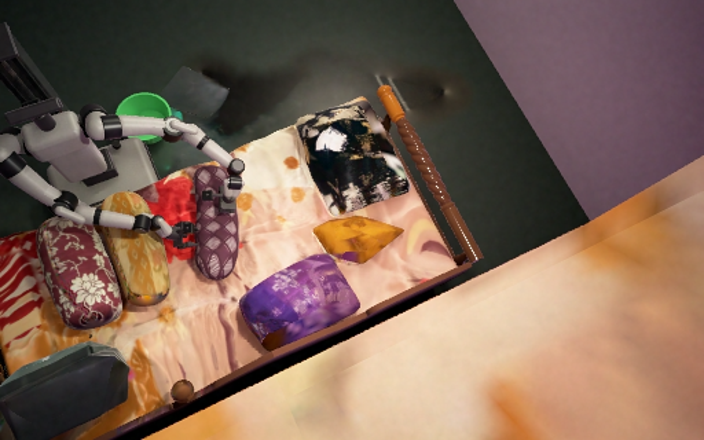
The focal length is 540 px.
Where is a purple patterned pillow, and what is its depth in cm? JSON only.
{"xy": [308, 282], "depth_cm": 225.6}
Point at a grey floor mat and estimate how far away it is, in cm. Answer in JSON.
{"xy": [193, 99], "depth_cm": 306.0}
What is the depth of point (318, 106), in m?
3.144
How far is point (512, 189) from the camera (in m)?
3.122
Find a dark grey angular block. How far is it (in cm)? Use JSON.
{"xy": [59, 400], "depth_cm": 187.5}
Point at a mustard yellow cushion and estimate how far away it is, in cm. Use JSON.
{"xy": [362, 245], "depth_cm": 236.4}
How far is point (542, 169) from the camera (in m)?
3.185
